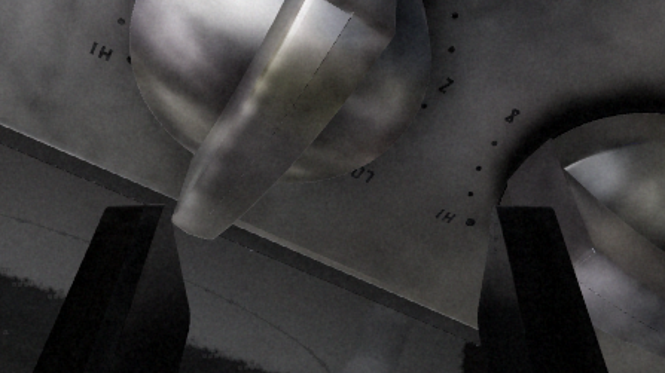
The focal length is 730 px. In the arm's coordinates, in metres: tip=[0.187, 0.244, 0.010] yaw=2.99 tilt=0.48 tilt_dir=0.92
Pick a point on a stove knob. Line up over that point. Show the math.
Stove knob: pixel (261, 60)
Where the gripper would land: (399, 22)
Offset right in the picture ≈ -0.017 m
Offset up in the picture ≈ 0.005 m (measured parallel to the ground, though from here the point appears below the landing spot)
Picture right, in the arm's axes = (cos(yaw), sin(yaw)) = (cos(2.99), sin(2.99)) = (-0.989, 0.151)
Picture up, in the arm's axes = (-sin(yaw), cos(yaw)) = (-0.151, -0.989)
Move = offset right × picture right + offset up × picture up = -0.017 × (-0.989, 0.151) + 0.005 × (-0.151, -0.989) = (0.016, -0.008) m
Goal = tip + move = (0.187, 0.244) + (0.016, -0.008) = (0.203, 0.236) m
Length of the move = √(0.016² + (-0.008)²) = 0.018 m
Lined up to begin with (within 0.02 m)? 0.018 < 0.02, so yes
